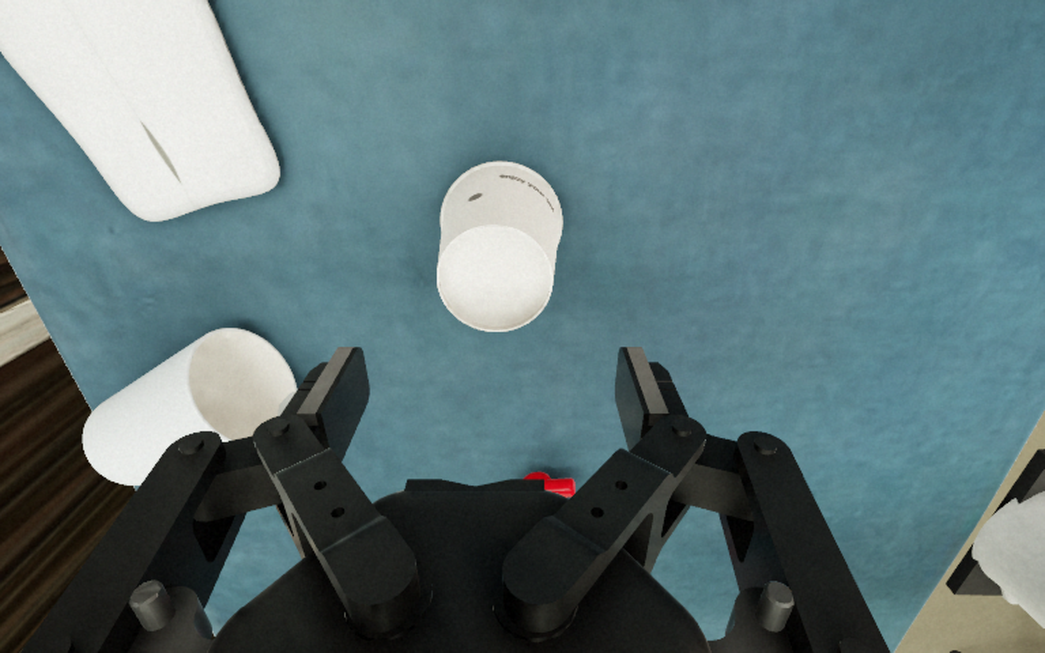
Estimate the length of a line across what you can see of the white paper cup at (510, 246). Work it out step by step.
True size ≈ 5.5 cm
Edge pixels: (440, 242), (556, 250)
Apparent size = √((556 − 440)² + (250 − 242)²) = 116 px
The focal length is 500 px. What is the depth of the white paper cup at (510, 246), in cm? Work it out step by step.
Depth = focal length × true size / apparent size = 500 × 5.5 / 116 = 23.7 cm
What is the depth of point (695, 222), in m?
0.30
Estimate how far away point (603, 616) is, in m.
0.08
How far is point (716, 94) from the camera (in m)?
0.27
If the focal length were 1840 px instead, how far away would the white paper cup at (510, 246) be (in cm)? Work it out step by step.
Depth = focal length × true size / apparent size = 1840 × 5.5 / 116 = 87.2 cm
